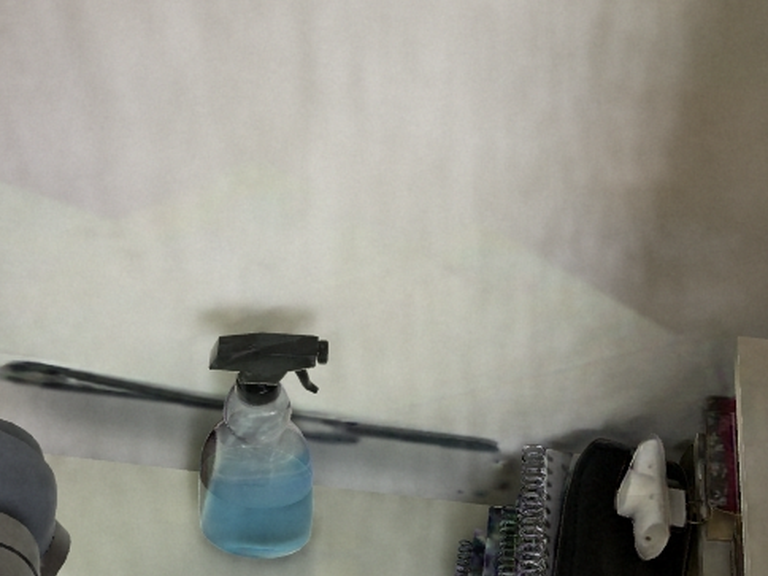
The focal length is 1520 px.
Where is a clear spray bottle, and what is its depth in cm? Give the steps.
Location: (251, 480)
Edge pixels: (199, 469), (312, 469)
Span in the image = 312 − 199 = 113 px
Physical span ≈ 9.0 cm
Distance = focal length × physical span ÷ span in the image = 1520 × 9.0 ÷ 113 = 121.1 cm
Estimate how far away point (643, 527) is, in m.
1.149
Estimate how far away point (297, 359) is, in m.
1.106
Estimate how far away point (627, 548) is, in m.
1.152
